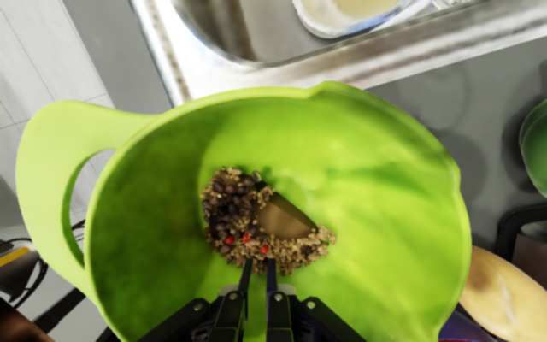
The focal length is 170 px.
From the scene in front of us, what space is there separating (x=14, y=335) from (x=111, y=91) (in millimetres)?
420

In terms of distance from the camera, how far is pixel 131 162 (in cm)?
7.8

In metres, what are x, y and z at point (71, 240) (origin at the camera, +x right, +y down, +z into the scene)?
(-0.099, 0.034, 0.083)

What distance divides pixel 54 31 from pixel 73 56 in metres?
0.13

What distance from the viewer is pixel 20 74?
36.18 inches

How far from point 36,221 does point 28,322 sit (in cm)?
39.9

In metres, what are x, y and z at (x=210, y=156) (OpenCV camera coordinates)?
(-0.048, -0.011, 0.129)

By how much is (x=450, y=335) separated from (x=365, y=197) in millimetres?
159

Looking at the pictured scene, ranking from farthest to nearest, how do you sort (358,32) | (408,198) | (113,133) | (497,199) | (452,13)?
(358,32)
(497,199)
(452,13)
(408,198)
(113,133)

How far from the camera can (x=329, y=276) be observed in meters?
0.15

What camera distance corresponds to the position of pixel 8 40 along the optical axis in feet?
2.87

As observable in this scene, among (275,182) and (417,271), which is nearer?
(417,271)

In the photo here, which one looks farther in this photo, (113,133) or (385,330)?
(385,330)

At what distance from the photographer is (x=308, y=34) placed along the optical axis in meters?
0.24

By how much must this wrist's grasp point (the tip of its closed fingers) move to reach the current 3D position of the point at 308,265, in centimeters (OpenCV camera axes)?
(4.4, 0.9, 2.2)

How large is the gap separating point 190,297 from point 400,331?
153 mm

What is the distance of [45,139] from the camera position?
7.0 centimetres

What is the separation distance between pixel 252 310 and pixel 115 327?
0.10 m

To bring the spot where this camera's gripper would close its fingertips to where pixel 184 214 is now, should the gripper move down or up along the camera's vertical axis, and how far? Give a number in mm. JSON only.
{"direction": "up", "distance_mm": 48}

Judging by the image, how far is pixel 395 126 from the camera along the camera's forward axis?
2.69 inches

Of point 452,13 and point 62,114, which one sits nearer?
point 62,114

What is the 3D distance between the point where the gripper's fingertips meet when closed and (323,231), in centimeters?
6.3

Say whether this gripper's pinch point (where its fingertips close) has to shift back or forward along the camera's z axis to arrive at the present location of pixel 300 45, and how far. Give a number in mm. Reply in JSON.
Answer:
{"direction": "forward", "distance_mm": 100}

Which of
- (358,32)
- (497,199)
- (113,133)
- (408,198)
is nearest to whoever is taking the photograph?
(113,133)

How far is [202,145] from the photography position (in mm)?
114

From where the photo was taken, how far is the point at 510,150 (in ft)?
0.51

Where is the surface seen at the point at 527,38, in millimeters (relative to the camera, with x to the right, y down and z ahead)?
(196, -102, 130)
